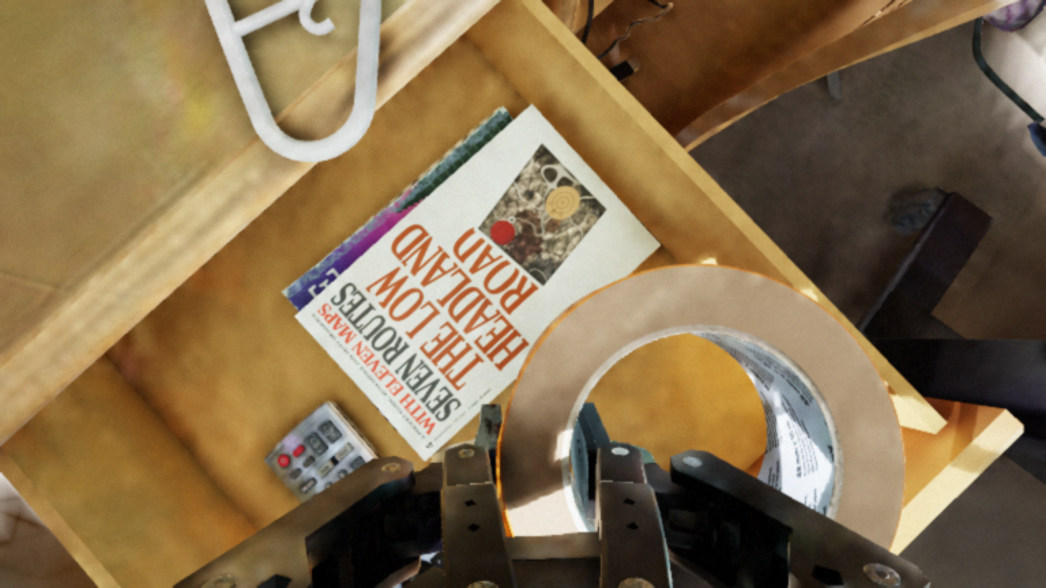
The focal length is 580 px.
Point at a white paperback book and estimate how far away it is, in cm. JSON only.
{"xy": [444, 306], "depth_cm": 32.0}
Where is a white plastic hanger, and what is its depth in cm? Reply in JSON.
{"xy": [293, 150], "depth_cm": 19.8}
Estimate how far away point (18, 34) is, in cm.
20.9
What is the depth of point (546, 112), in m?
0.36
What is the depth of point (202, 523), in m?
0.32
